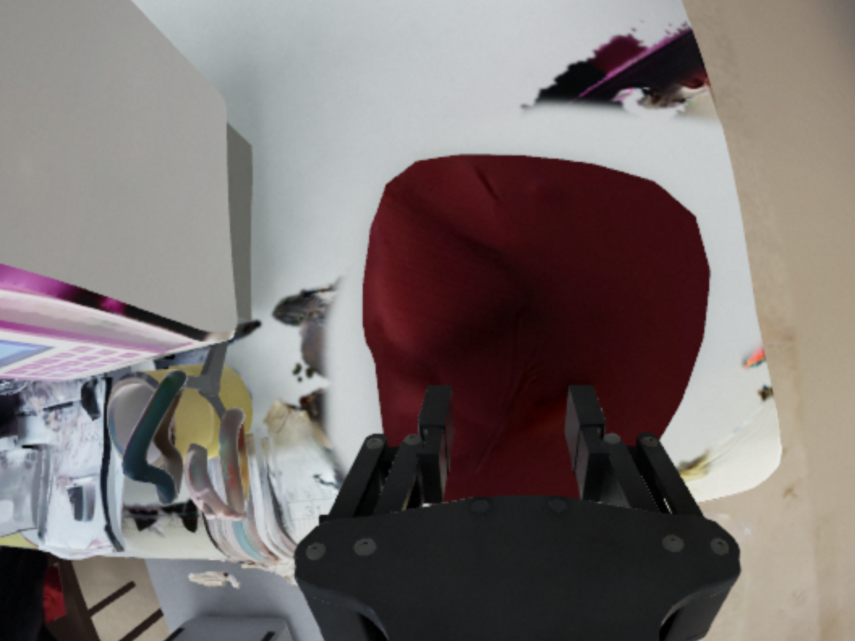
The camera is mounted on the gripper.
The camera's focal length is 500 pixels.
the spot at (x=183, y=123) horizontal side vs hand	Left
fingertip line-up move for the spot at (x=65, y=432)	Left by 28 centimeters, down by 6 centimeters
the spot at (x=659, y=407) sideways correction	Right by 8 centimeters
approach-axis distance from the gripper tips to the spot at (x=65, y=432)	6 centimeters
